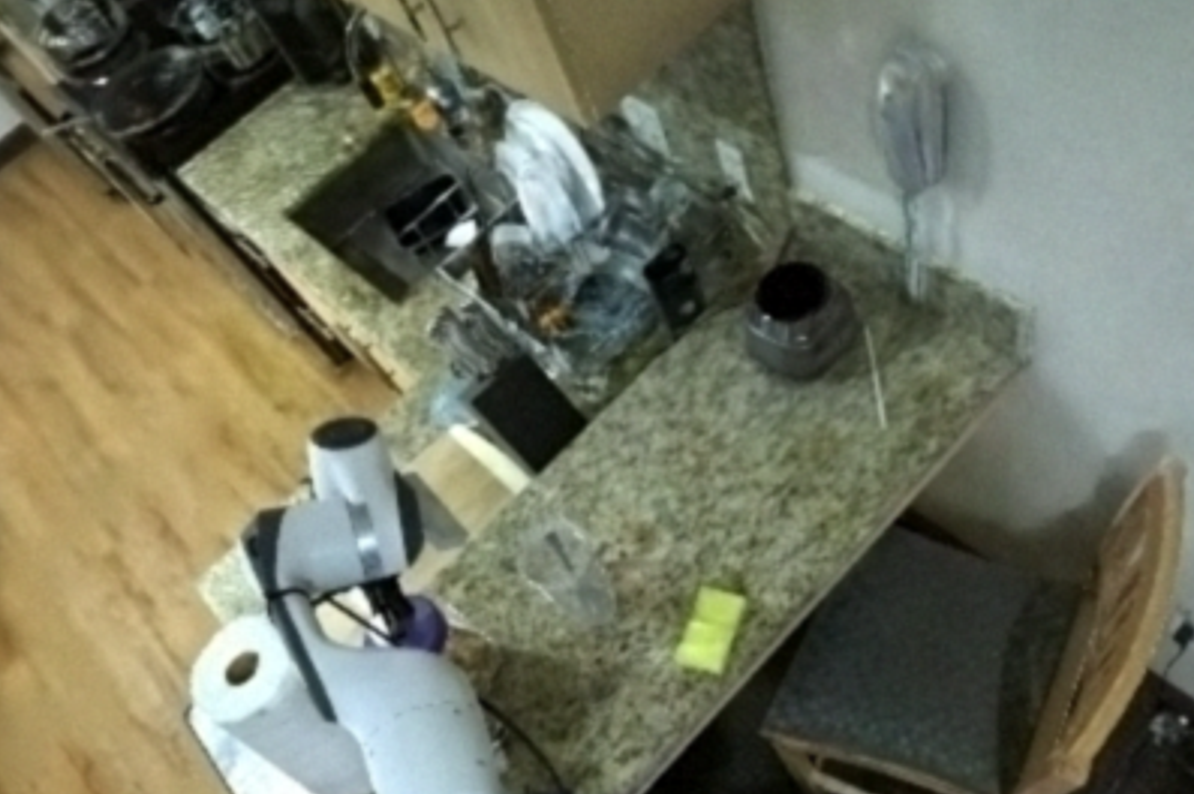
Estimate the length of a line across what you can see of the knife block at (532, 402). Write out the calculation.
True size ~ 14.2 cm
Edges: (492, 438), (556, 382)
Size in the image = sqrt((556 - 492)**2 + (438 - 382)**2) = 85 px
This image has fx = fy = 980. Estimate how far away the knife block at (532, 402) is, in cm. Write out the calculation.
Depth = focal length * true size / size in the image = 980 * 14.2 / 85 = 163.7 cm
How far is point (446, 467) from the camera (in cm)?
179.8
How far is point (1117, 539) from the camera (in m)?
1.508
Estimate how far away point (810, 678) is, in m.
1.725
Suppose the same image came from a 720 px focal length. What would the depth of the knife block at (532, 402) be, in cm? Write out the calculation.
Depth = focal length * true size / size in the image = 720 * 14.2 / 85 = 120.3 cm
